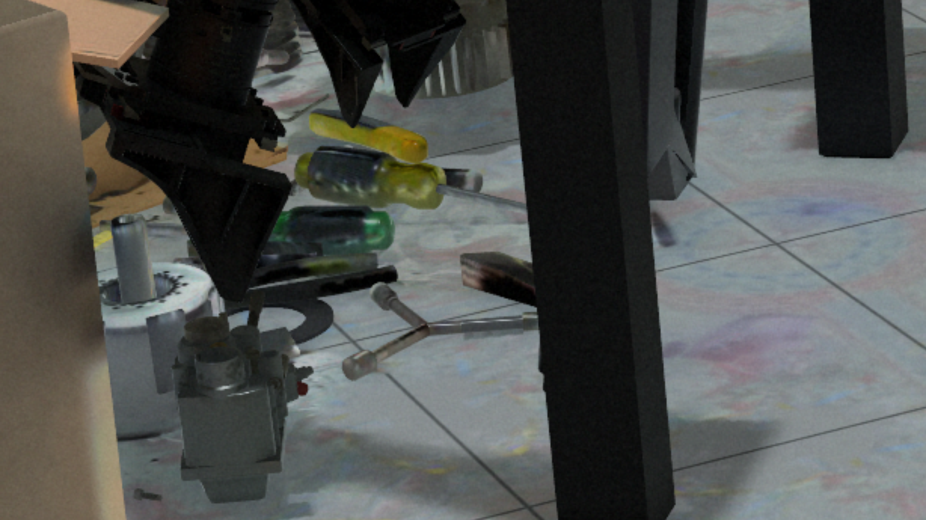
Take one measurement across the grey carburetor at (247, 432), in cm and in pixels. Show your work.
Actual size ≈ 10.2 cm
Edges: (238, 325), (253, 500)
Size in the image = √((253 − 238)² + (500 − 325)²) = 176 px
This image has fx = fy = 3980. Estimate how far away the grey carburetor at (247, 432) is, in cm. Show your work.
Depth = focal length × actual size / size in the image = 3980 × 10.2 / 176 = 230.7 cm
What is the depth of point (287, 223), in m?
2.627
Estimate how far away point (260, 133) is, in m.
2.182
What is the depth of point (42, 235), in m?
1.717
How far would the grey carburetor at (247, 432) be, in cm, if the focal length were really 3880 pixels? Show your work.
Depth = focal length × actual size / size in the image = 3880 × 10.2 / 176 = 224.9 cm
